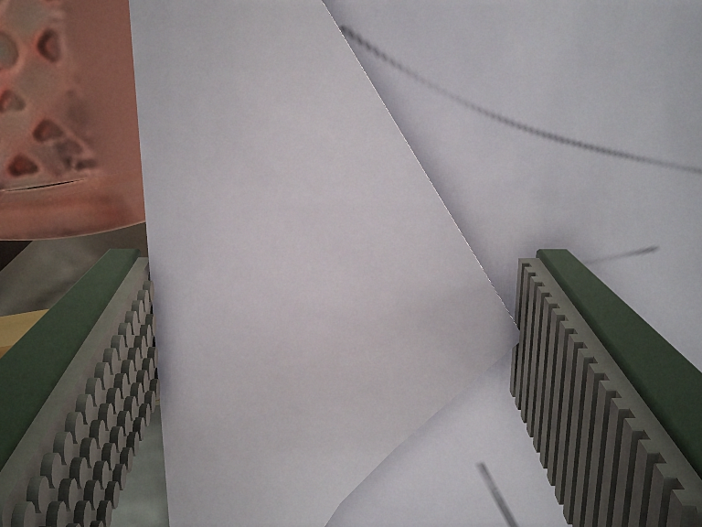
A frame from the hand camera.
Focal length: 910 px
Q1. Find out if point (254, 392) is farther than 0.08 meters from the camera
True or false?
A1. True

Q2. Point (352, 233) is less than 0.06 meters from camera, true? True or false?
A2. False

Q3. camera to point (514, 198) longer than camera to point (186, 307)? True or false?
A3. True

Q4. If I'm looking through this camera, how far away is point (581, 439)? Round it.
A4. 0.10 meters

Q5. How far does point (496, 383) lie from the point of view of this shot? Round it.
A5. 0.16 meters

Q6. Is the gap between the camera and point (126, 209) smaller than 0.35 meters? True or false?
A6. False

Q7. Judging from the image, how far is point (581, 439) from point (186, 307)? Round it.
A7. 0.06 meters

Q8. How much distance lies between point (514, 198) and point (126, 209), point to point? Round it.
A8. 0.43 meters

